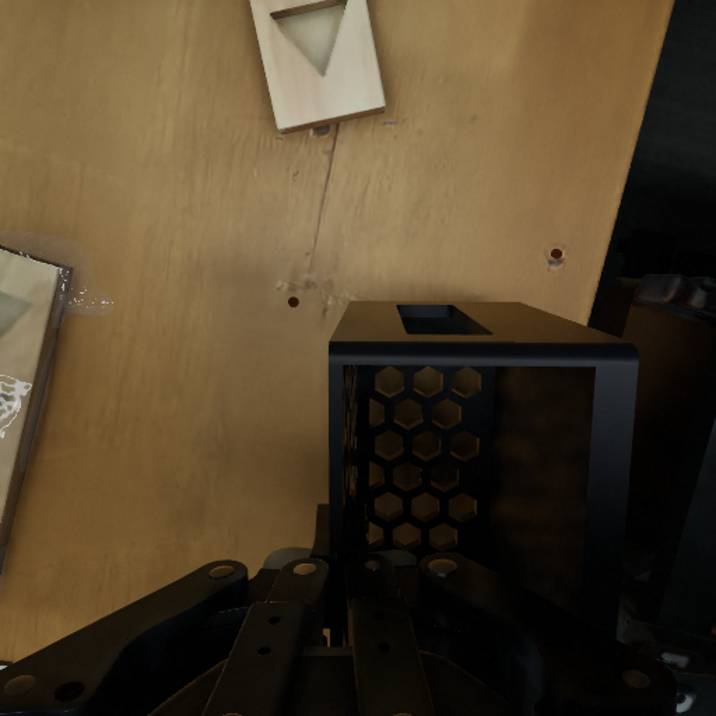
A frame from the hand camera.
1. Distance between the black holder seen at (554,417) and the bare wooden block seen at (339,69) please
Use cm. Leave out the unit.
19.2
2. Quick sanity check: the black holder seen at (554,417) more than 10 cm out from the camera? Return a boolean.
True
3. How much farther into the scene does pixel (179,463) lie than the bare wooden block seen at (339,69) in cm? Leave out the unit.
4.4
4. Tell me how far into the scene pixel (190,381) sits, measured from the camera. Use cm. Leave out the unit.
32.3
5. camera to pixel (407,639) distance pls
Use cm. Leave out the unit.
11.6
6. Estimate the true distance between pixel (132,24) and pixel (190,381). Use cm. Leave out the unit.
17.5
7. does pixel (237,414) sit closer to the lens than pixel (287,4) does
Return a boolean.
False
